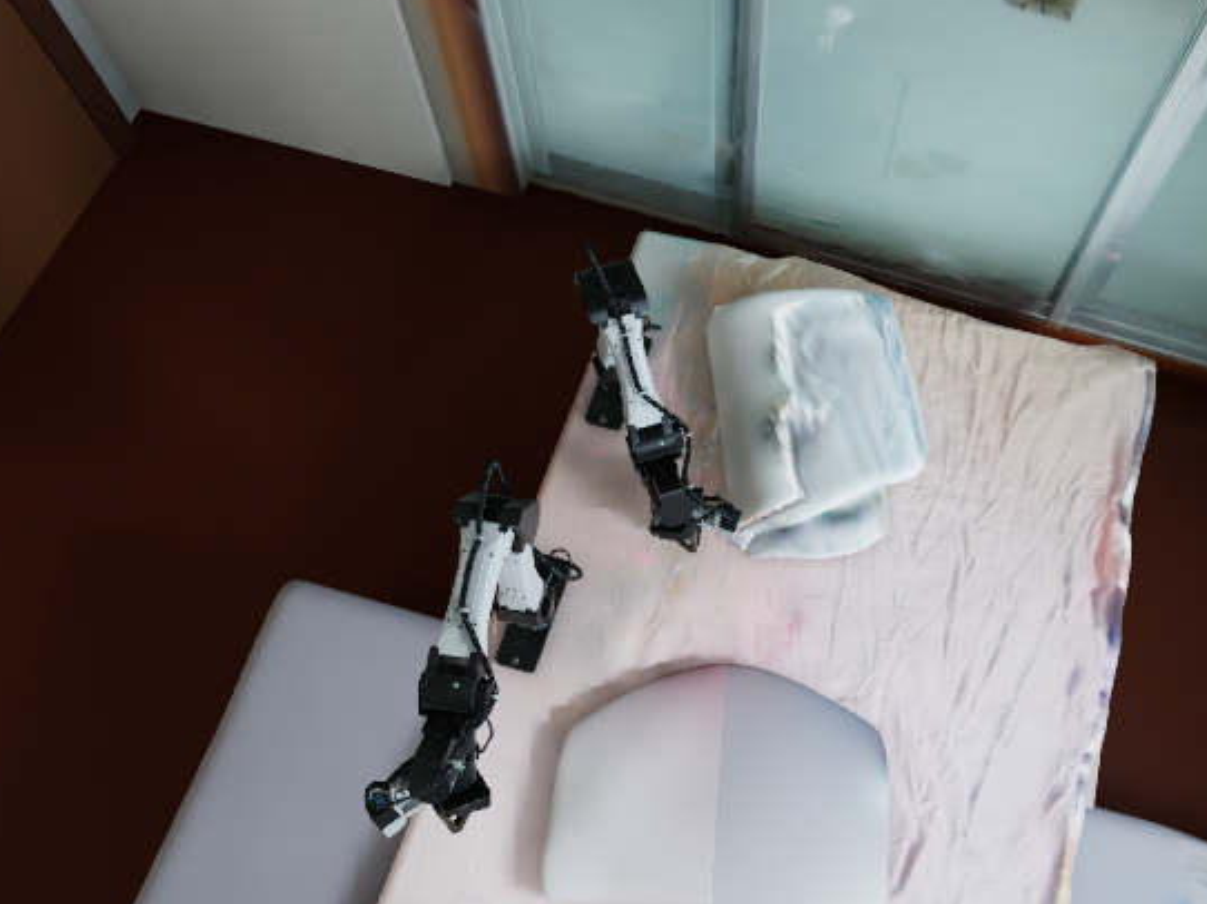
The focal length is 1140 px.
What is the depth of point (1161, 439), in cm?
258.2
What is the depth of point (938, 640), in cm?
193.4
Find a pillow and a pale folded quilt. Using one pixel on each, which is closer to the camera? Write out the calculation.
Pillow: at (811, 782), depth ≈ 176.4 cm
Pale folded quilt: at (822, 379), depth ≈ 198.9 cm
Compare the depths: 176.4 < 198.9
Answer: pillow
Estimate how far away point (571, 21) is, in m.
2.370
